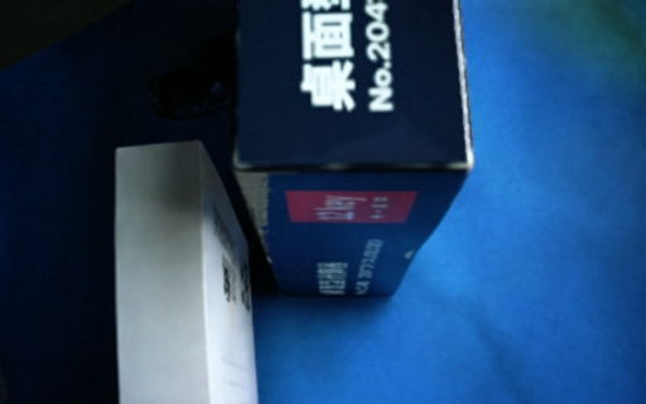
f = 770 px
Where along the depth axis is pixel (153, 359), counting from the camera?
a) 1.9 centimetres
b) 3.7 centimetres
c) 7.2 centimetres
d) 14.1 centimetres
d) 14.1 centimetres
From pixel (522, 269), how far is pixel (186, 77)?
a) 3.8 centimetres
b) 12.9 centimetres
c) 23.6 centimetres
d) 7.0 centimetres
b) 12.9 centimetres
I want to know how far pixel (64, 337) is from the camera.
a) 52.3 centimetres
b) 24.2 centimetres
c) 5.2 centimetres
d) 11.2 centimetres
b) 24.2 centimetres
